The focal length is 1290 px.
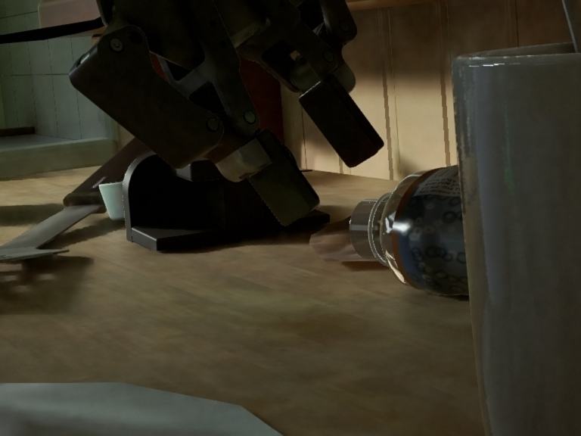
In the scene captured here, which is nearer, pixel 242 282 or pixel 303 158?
pixel 242 282

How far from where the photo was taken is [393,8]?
37.86 inches

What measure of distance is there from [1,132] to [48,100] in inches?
4.65

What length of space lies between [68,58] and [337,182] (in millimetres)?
885

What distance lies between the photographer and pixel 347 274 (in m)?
0.563

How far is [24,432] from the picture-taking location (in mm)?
365

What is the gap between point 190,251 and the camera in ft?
2.158

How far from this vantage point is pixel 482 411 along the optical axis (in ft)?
0.791

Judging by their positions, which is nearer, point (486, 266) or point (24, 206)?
point (486, 266)

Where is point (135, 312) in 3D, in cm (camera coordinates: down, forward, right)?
(3.8, 51.9, -6.2)

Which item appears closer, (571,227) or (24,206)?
(571,227)

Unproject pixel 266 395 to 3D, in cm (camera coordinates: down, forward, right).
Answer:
(5.3, 38.5, -0.7)

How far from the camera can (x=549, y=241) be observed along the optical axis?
8.20 inches

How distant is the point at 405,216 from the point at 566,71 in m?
0.295

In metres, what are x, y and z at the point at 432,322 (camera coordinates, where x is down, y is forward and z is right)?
(0.037, 0.461, 0.051)

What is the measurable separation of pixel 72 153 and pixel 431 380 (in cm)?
121.5

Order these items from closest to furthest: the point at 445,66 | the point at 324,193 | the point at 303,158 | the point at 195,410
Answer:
1. the point at 195,410
2. the point at 324,193
3. the point at 445,66
4. the point at 303,158

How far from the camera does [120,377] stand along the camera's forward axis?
42.1cm

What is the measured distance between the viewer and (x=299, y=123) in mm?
1130

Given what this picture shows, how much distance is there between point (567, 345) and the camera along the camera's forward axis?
20.9 cm

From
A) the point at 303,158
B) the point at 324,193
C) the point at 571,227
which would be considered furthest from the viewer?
the point at 303,158

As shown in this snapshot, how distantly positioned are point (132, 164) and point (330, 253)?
145 millimetres
